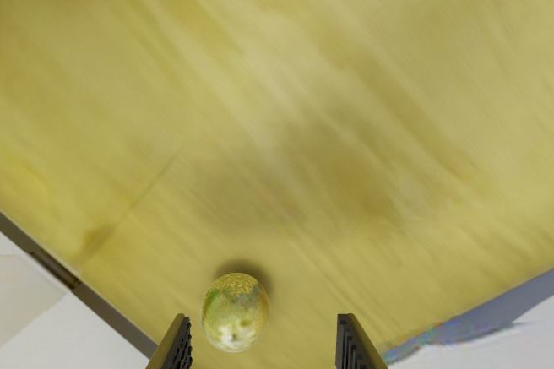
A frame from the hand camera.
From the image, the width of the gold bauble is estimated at 4.7 cm.
